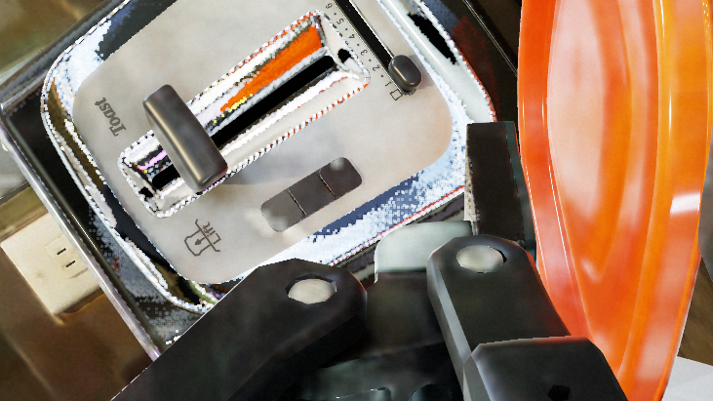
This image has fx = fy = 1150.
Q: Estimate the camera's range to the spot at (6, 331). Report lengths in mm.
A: ~907 mm
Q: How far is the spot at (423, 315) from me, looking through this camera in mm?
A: ~125 mm
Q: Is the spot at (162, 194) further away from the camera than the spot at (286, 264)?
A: yes
